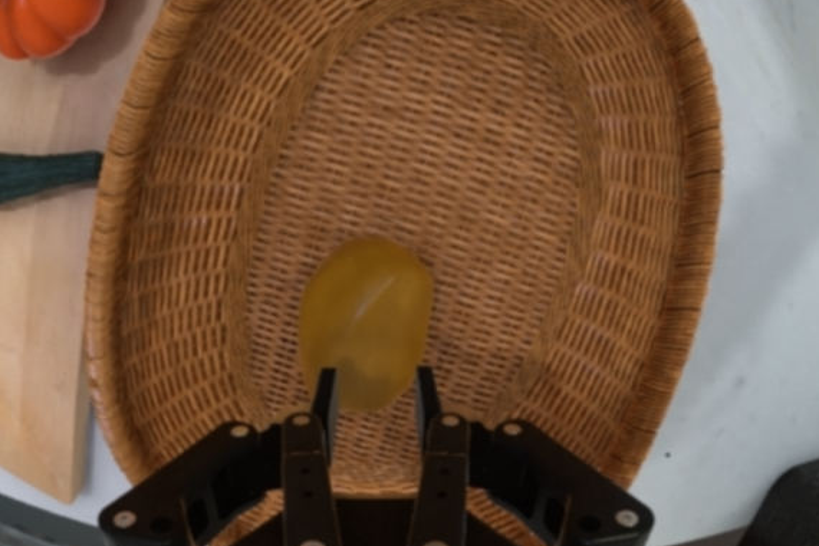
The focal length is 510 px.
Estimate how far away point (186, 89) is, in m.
0.20
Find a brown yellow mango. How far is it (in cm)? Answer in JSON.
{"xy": [345, 318], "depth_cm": 20.7}
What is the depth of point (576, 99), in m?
0.25
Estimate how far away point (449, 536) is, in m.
0.09
